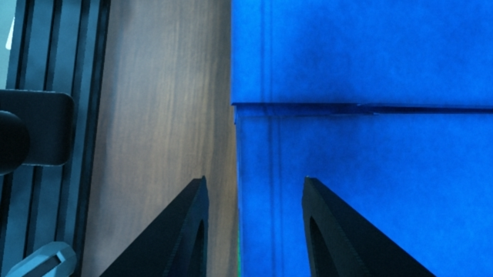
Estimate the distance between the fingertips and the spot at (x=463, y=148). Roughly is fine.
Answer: 10 cm.
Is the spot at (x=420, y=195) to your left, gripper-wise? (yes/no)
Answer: No.
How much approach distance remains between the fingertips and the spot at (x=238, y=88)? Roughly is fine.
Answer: 5 cm.
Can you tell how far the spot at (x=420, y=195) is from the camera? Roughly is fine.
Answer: 13 cm.
